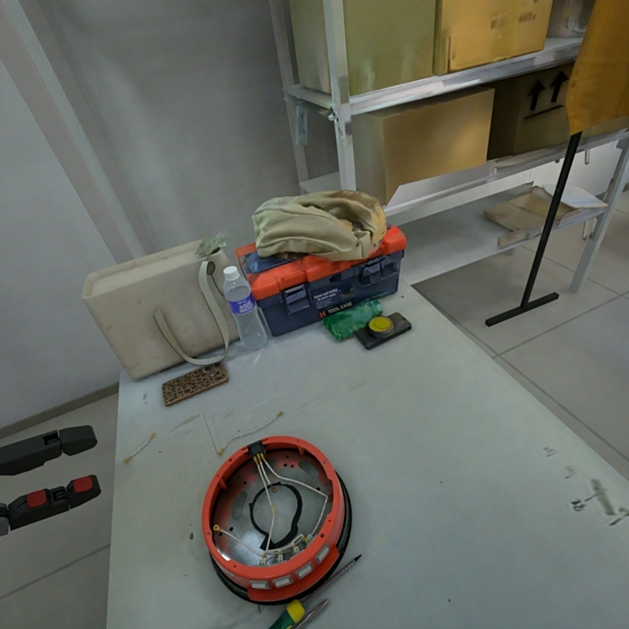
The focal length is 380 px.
Which is closest to the camera between the beige handbag located at (137, 297) and the spot at (445, 54)?
beige handbag located at (137, 297)

Can you tell how far the clear water bottle located at (250, 335) is from the camera? In centimetres, please.
91.6

Next, the distance between the clear water bottle located at (250, 335) and the beige handbag located at (137, 297). In centimetres, please.
26.4

At what distance from the camera does the green plastic bag located at (333, 323) appear? In centimetres, please.
94.5

am i right that the spot at (500, 40) is further from camera than the spot at (271, 256)
Reply YES or NO.
YES

From this vantage point, how far off is the leopard print phone located at (219, 376)? In centimetres, please.
88.2

